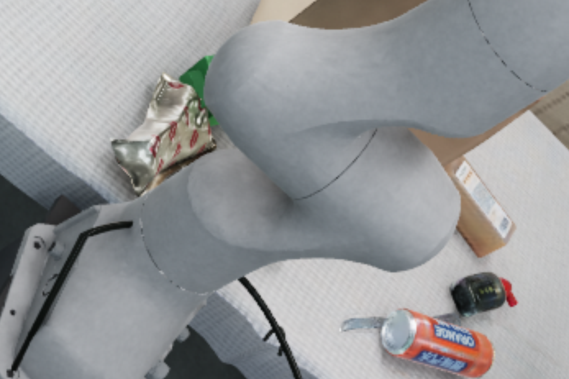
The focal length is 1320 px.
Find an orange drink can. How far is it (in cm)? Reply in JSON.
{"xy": [463, 345], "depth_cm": 157.0}
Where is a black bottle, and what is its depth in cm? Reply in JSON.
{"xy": [479, 286], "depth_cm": 169.1}
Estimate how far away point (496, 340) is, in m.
1.719
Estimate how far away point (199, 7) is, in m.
1.621
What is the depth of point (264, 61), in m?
1.032
